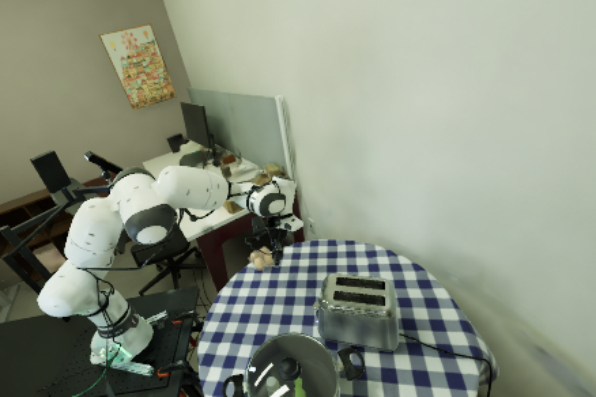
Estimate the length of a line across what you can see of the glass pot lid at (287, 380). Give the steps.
Actual size ≈ 24.3 cm
Endpoints: (246, 380), (339, 380)
Size in pixels = 339 - 246 = 93 px
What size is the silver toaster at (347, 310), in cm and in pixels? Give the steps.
Actual size ≈ 25.6 cm
Endpoints: (313, 308), (397, 315)
Size in pixels = √((397 - 313)² + (315 - 308)²) = 84 px
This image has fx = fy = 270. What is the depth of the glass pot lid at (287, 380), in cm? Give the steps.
Depth = focal length × actual size / size in pixels = 270 × 24.3 / 93 = 70.5 cm
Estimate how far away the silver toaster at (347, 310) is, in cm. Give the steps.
Depth = focal length × actual size / size in pixels = 270 × 25.6 / 84 = 82.3 cm
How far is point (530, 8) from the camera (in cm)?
59.1
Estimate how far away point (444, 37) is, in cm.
75.0
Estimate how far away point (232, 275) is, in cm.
237.7
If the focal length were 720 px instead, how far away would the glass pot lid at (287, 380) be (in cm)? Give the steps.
Depth = focal length × actual size / size in pixels = 720 × 24.3 / 93 = 188.1 cm
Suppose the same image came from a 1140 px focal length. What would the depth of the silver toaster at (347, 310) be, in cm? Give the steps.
Depth = focal length × actual size / size in pixels = 1140 × 25.6 / 84 = 347.4 cm
